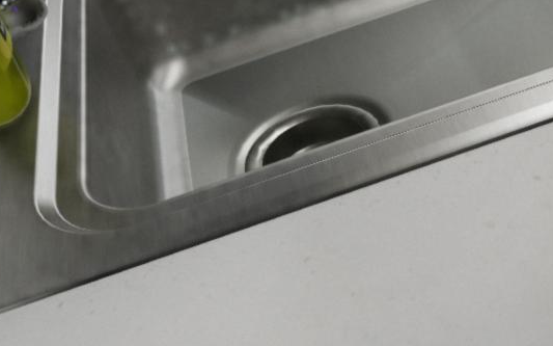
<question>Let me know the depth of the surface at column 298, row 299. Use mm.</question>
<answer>About 533 mm.</answer>
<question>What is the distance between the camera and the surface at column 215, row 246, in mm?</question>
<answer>About 581 mm.</answer>
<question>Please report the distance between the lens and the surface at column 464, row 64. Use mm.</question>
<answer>About 856 mm.</answer>
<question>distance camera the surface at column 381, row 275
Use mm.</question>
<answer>About 527 mm.</answer>
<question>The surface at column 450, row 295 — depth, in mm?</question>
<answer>About 503 mm.</answer>
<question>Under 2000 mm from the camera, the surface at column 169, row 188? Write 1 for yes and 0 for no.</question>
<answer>1</answer>
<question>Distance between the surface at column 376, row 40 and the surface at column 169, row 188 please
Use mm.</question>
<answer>About 221 mm.</answer>
